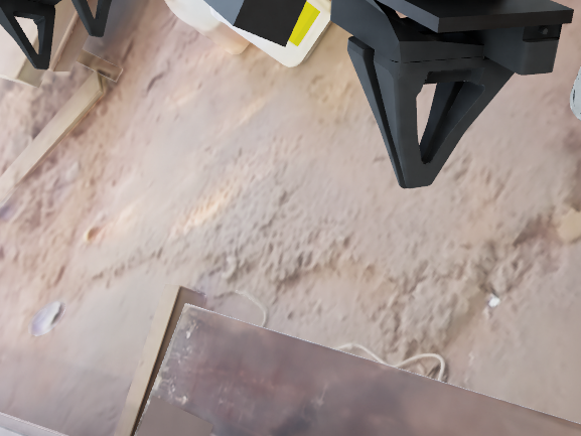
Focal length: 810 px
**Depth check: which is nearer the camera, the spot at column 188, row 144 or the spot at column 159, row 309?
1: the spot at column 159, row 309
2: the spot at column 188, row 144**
1

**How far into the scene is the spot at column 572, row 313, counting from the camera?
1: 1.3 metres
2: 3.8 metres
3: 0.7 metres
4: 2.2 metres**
1

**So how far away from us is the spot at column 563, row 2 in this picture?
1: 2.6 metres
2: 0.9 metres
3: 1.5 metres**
3

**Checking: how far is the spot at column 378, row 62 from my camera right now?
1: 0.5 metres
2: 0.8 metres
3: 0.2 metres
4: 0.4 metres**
4

